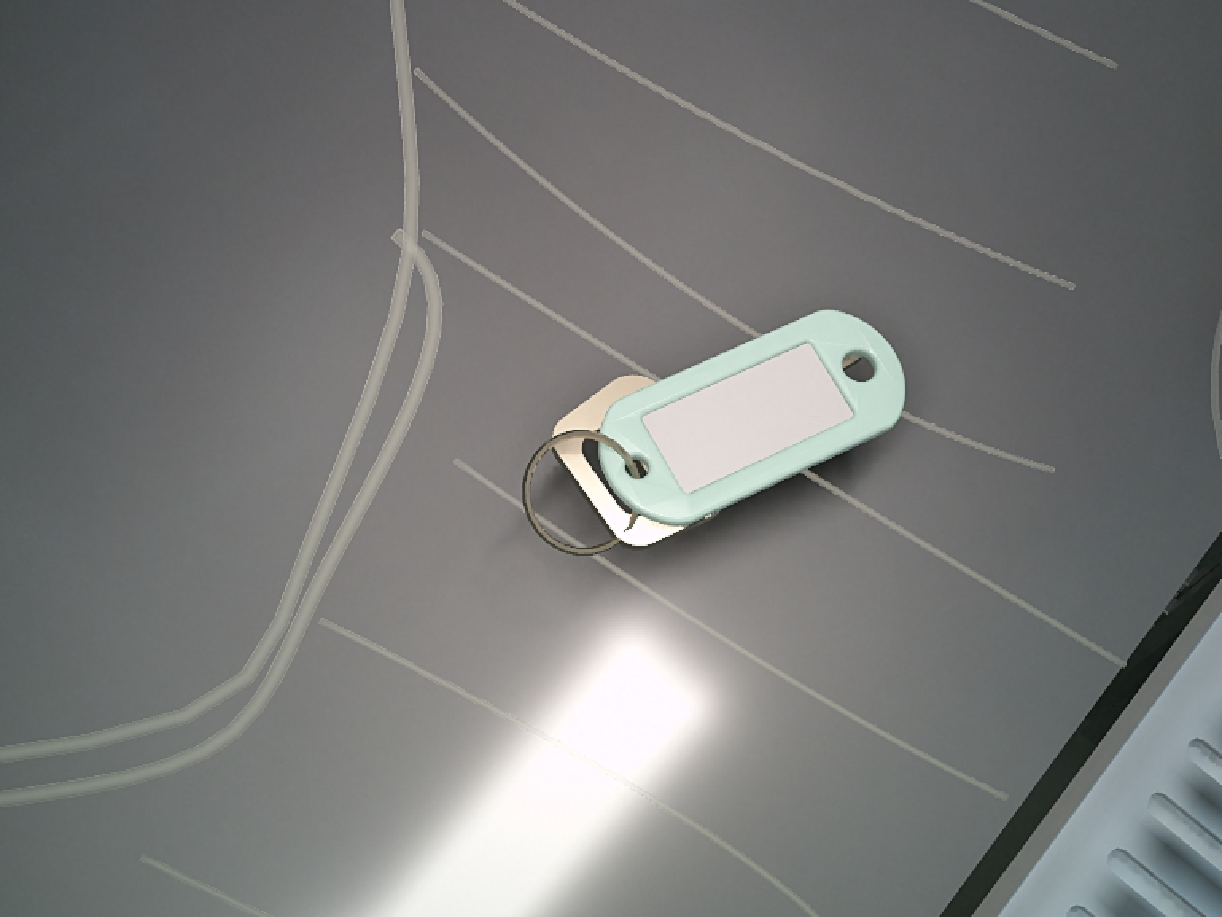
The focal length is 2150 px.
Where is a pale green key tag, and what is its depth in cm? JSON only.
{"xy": [767, 409], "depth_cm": 31.8}
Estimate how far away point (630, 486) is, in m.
0.309
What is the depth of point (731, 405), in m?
0.318
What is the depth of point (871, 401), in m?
0.321
